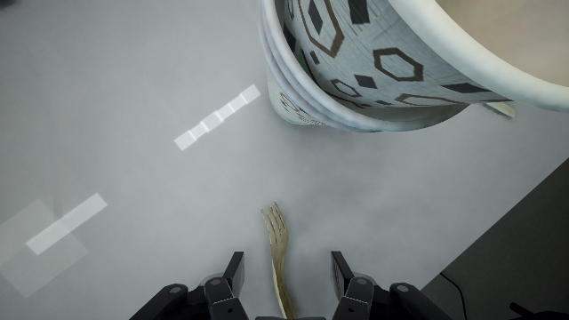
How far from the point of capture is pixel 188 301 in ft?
0.378

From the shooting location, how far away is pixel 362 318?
9.0cm

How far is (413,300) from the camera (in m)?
0.107

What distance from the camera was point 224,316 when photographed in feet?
0.302

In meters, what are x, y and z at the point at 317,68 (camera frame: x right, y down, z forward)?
(0.010, -0.028, 0.071)

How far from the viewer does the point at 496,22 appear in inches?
3.13

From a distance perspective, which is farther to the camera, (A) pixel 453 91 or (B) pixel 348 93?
(B) pixel 348 93

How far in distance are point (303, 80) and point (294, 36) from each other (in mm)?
15

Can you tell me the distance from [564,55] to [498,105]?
228mm

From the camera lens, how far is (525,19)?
7.1 cm

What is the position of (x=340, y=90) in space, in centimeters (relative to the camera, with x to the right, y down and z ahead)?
(1.8, -2.2, 7.3)

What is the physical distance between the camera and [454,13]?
9.4cm

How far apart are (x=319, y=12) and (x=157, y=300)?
5.11 inches

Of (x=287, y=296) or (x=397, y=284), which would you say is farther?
(x=287, y=296)

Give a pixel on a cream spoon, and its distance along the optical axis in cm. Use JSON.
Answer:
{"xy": [506, 109], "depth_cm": 23.4}

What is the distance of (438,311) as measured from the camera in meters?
0.100

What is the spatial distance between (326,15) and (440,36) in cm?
2.6

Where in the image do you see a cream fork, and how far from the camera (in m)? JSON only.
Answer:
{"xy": [277, 252], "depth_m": 0.192}

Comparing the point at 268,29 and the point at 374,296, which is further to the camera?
the point at 374,296
